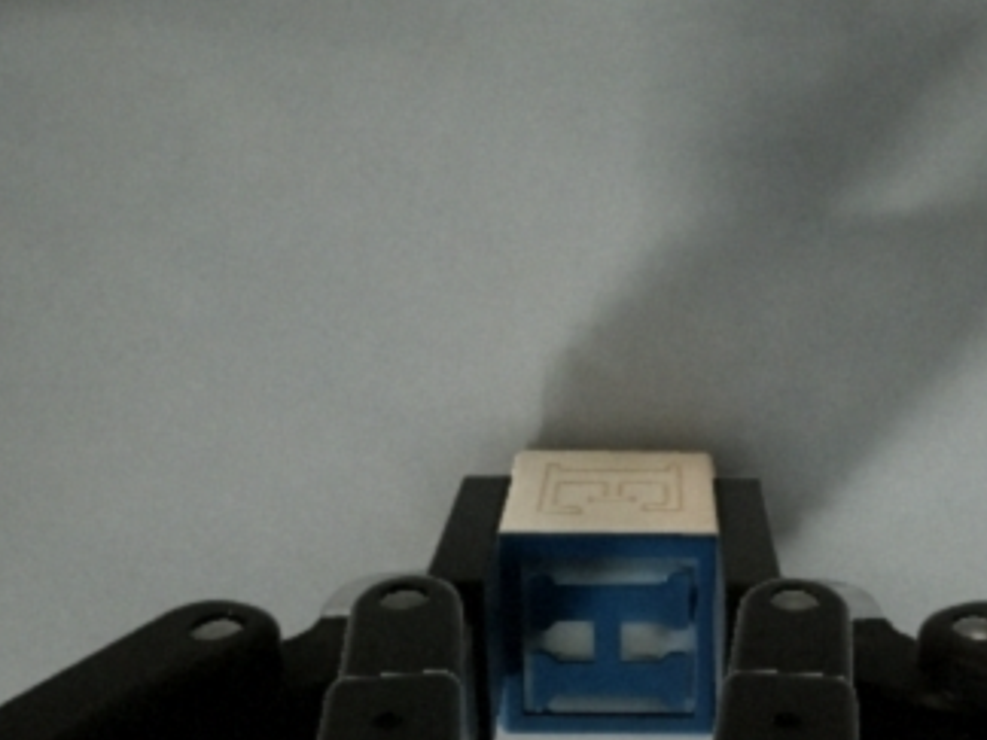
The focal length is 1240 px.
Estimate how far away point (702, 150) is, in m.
0.17
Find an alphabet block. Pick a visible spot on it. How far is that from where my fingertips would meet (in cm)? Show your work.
Where the fingertips would meet: at (613, 542), depth ≈ 18.0 cm
Alphabet block: at (629, 558), depth ≈ 15.9 cm
Forward = object depth - fingertip depth = 15.9 - 18.0 = -2.1 cm
Right of the fingertips ≈ 0.3 cm
Down from the fingertips ≈ -0.1 cm
Total distance = √(forward² + right² + down²) = √((-2.1)² + 0.3² + (-0.1)²) = 2.1 cm
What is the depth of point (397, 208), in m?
0.18
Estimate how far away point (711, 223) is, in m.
0.18
